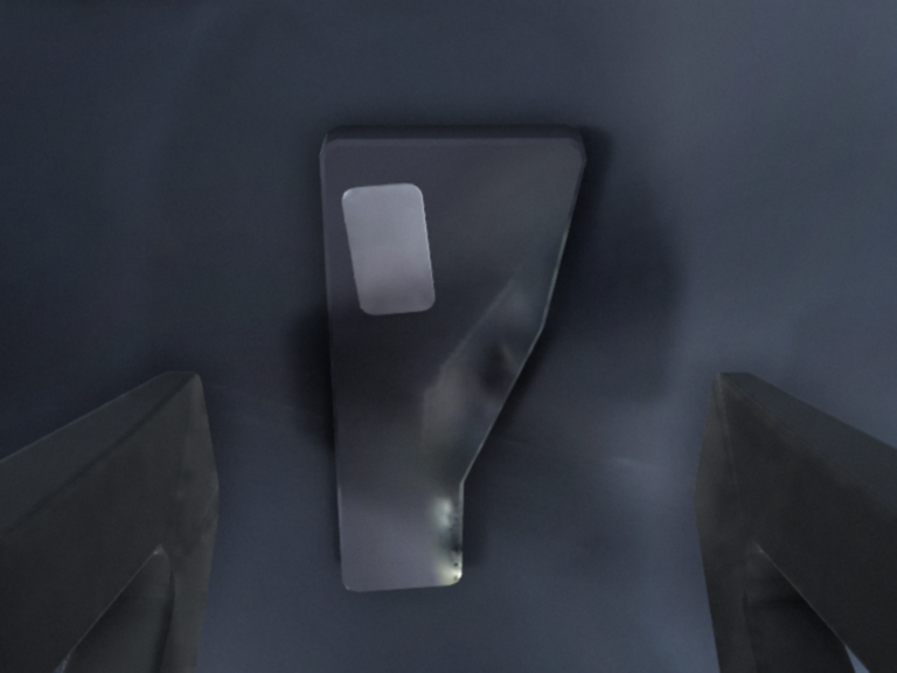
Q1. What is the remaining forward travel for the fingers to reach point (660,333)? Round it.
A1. The axial distance from the jaws to point (660,333) is 1 centimetre.

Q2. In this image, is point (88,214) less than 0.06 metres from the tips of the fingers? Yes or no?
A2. Yes

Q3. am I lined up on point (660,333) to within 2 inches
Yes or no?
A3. Yes

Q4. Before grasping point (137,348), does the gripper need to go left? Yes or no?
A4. Yes

